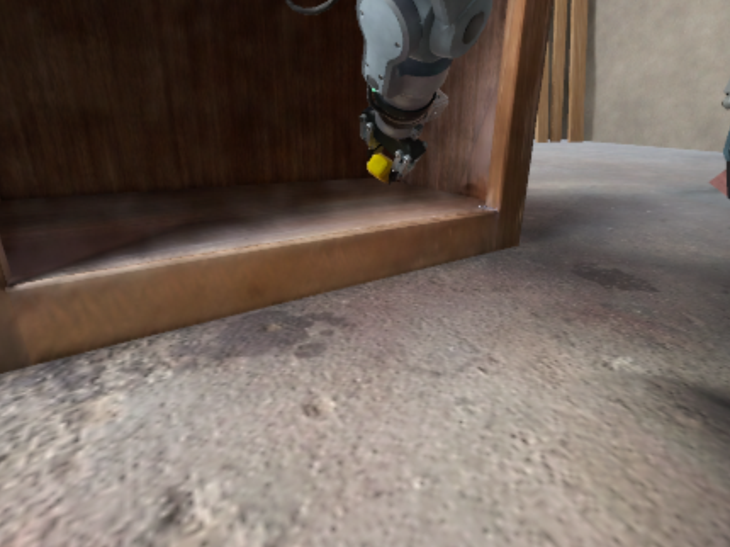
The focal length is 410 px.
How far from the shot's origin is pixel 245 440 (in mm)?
266

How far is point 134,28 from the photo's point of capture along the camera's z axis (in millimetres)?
621

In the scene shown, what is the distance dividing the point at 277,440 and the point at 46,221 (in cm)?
42.5

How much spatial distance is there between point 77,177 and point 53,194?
3.9cm

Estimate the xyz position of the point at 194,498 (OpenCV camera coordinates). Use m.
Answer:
(-0.087, 0.118, 0.230)

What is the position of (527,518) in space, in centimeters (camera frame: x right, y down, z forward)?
(8.5, 12.5, 20.6)

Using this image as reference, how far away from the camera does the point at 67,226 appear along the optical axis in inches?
19.08

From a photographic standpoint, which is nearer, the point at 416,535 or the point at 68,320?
the point at 416,535

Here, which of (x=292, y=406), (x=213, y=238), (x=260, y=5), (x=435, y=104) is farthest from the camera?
(x=260, y=5)

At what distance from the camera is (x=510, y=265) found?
1.800ft

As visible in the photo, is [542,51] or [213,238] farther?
[542,51]

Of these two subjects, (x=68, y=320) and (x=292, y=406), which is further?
(x=68, y=320)

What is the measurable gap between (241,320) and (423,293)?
196 mm

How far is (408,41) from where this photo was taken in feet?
0.990

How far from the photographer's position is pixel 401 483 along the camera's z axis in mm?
230

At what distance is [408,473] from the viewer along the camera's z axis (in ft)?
0.776

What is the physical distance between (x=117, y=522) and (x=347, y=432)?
0.122 meters

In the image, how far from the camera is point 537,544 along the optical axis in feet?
0.637

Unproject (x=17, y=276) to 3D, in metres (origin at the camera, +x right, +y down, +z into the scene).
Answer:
(-0.264, 0.001, 0.344)

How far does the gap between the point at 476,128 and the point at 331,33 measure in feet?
1.137

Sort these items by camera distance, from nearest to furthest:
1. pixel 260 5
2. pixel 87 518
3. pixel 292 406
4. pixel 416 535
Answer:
1. pixel 416 535
2. pixel 87 518
3. pixel 292 406
4. pixel 260 5

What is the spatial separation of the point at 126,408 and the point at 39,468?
5.2 cm

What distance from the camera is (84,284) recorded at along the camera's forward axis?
0.348m
